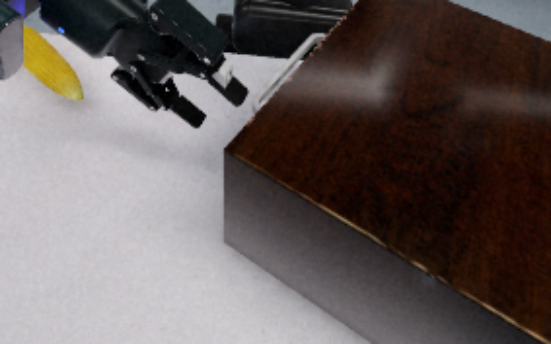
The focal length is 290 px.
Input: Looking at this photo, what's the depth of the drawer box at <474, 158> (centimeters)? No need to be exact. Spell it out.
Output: Twenty-two centimetres
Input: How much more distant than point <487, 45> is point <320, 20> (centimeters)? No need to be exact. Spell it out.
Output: Twenty-eight centimetres
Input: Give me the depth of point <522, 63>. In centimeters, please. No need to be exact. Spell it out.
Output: Thirty centimetres
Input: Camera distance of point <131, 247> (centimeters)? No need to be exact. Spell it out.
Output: Thirty-five centimetres
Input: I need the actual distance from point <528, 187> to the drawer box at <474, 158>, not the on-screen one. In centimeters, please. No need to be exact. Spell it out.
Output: Four centimetres
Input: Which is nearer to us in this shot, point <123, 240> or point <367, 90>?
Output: Point <367, 90>
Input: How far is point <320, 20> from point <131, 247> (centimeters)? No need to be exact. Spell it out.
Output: Fifty-three centimetres
